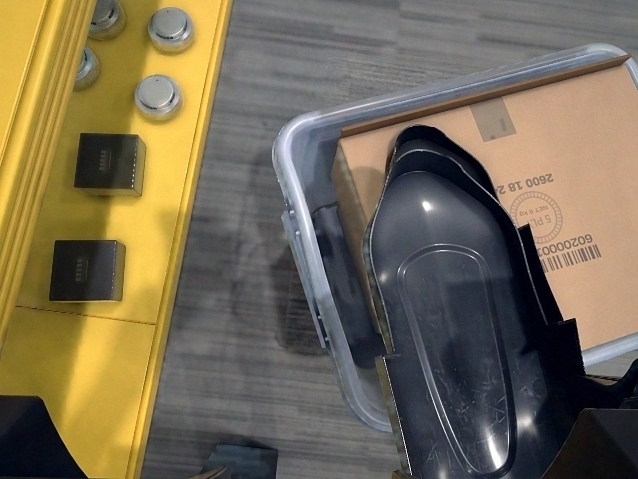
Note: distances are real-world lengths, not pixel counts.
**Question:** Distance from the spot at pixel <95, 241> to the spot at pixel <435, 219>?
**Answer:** 67.7 cm

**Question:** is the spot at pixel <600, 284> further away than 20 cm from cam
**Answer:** yes

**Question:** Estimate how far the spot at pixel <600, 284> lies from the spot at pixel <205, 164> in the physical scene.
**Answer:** 92.5 cm

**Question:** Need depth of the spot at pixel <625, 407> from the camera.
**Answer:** 21.9 cm

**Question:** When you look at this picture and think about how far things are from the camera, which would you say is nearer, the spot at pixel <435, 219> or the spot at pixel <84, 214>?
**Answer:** the spot at pixel <435, 219>

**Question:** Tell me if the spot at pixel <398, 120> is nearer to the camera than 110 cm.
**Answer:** yes

